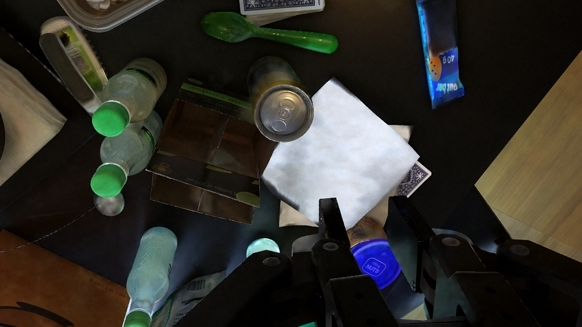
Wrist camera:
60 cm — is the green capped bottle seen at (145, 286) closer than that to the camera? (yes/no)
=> yes
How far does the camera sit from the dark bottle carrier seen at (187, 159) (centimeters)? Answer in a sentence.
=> The image puts the dark bottle carrier seen at (187, 159) at a depth of 40.3 cm.
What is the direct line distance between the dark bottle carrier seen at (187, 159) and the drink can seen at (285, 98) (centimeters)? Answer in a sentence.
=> The real-world distance between the dark bottle carrier seen at (187, 159) and the drink can seen at (285, 98) is approximately 11.8 cm.
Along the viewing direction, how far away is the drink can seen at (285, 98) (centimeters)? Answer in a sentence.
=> From the viewpoint of this photo, the drink can seen at (285, 98) is 36.5 cm away.
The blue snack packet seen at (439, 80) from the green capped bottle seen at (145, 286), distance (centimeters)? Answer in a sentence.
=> The distance from the blue snack packet seen at (439, 80) to the green capped bottle seen at (145, 286) is 43.3 cm.
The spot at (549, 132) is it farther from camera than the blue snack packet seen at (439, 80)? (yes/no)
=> yes
